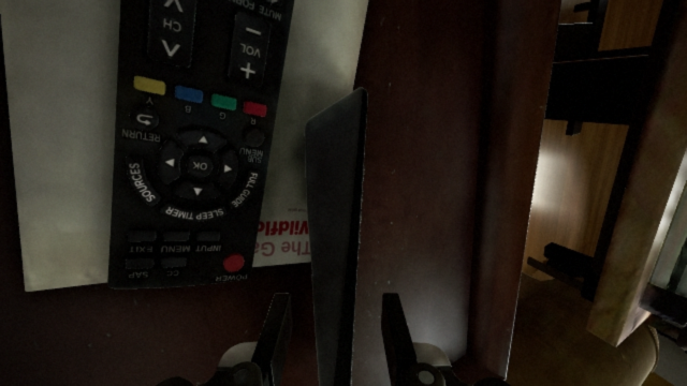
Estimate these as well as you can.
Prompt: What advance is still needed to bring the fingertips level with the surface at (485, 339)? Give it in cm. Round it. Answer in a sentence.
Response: Counting only the direction the gripper points, the surface at (485, 339) is ahead of the jaw tips by 11 cm.

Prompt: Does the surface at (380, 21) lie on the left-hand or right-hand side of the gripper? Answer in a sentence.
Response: To line up with the surface at (380, 21), the gripper must shift right.

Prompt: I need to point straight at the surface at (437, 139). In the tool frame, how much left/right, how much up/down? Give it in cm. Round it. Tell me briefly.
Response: Move the gripper 7 cm right and 7 cm up.

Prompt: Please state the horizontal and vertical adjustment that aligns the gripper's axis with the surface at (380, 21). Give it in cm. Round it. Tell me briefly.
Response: Move 2 cm right and 13 cm up.

